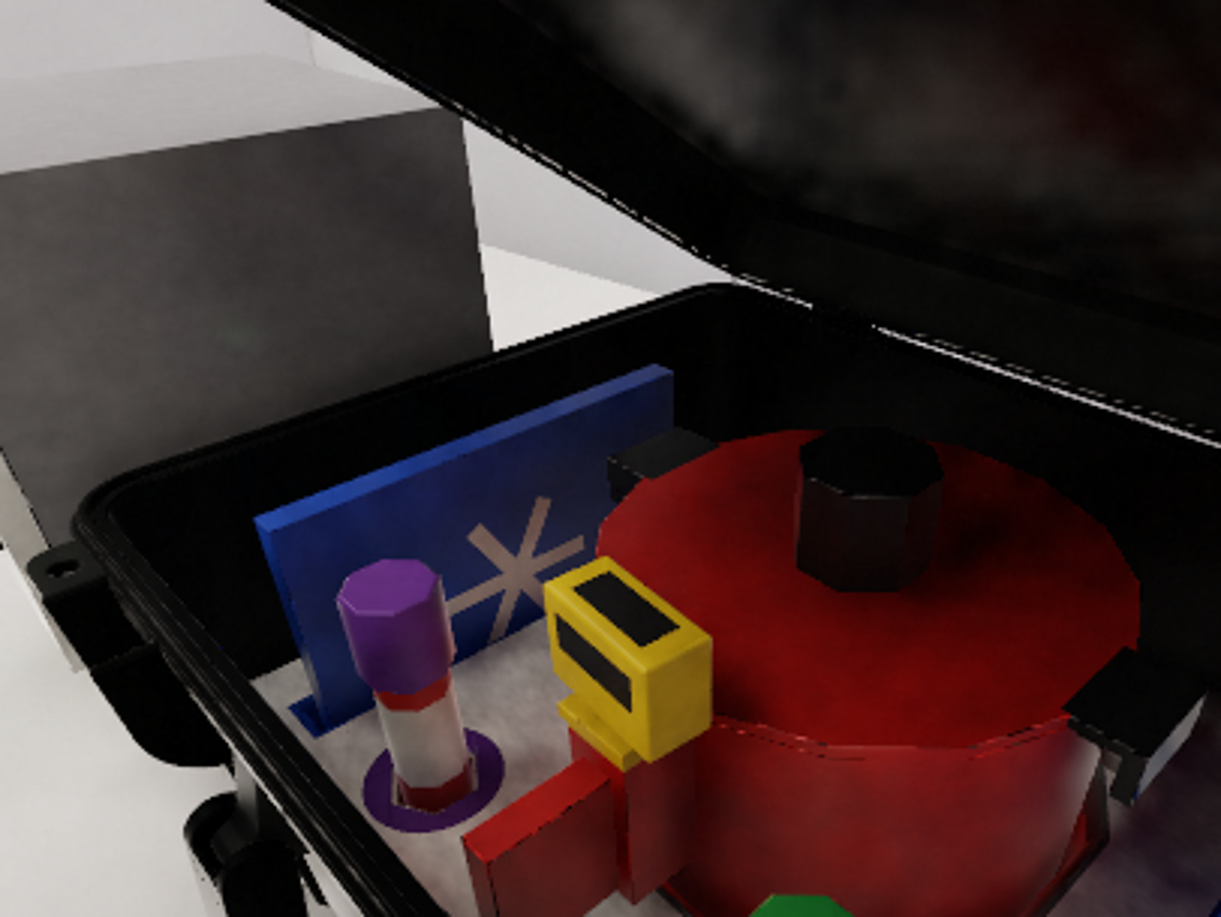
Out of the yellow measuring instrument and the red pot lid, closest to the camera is the yellow measuring instrument.
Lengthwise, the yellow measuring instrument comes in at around 3.6 centimeters.
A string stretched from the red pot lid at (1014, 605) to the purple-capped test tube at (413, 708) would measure 12.6 centimeters.
